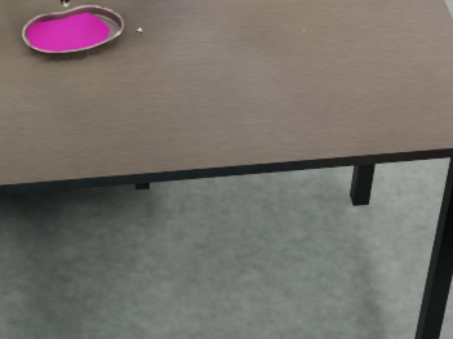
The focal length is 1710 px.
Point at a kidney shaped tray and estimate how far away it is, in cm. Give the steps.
Pixel: (98, 12)
Edge pixels: (24, 41), (123, 21)
Apparent size = √((123 − 24)² + (41 − 21)²) = 101 px
Actual size ≈ 20.1 cm
Distance = focal length × actual size / apparent size = 1710 × 20.1 / 101 = 340.3 cm
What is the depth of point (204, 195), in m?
4.094
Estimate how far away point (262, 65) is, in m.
3.322
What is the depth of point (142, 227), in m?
3.988
